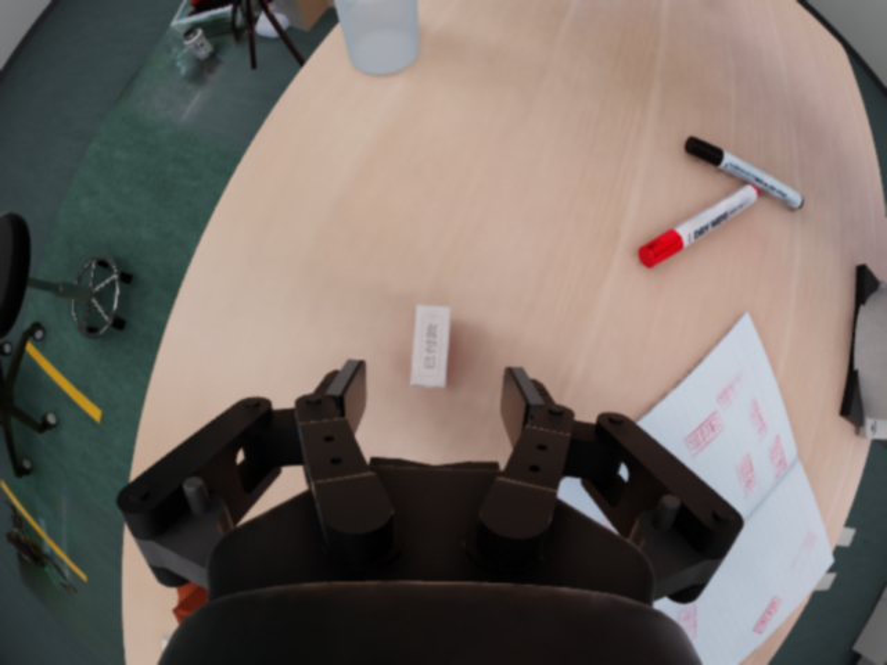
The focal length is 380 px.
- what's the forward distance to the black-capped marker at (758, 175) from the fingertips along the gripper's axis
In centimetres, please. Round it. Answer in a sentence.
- The forward offset of the black-capped marker at (758, 175) from the gripper's fingertips along the gripper's axis is 11 cm.
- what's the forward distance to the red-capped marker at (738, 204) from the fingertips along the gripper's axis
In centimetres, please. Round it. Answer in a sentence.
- The forward offset of the red-capped marker at (738, 204) from the gripper's fingertips along the gripper's axis is 9 cm.
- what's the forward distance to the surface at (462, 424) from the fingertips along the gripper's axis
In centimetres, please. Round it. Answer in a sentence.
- The forward offset of the surface at (462, 424) from the gripper's fingertips along the gripper's axis is 6 cm.
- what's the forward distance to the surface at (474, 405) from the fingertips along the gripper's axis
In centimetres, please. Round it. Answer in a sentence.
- The forward offset of the surface at (474, 405) from the gripper's fingertips along the gripper's axis is 6 cm.
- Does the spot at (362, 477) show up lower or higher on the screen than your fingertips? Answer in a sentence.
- In the image, the spot at (362, 477) appears lower than the fingertips.
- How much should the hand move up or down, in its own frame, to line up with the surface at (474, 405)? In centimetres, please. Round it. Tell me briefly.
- It's 4 cm down.
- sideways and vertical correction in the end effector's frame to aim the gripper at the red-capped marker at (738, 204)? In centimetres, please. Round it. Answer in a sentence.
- It's 23 cm right and 10 cm up in the gripper's frame.
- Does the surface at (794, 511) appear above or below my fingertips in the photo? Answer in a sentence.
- In the photo, the surface at (794, 511) is below the fingertips.
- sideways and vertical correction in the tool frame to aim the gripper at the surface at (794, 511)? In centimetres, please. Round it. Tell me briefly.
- It's 32 cm right and 15 cm down.
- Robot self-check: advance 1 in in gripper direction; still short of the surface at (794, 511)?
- no
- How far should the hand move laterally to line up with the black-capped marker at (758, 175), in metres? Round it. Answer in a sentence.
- The left/right displacement of the black-capped marker at (758, 175) relative to the tool tip is 0.27 m right.
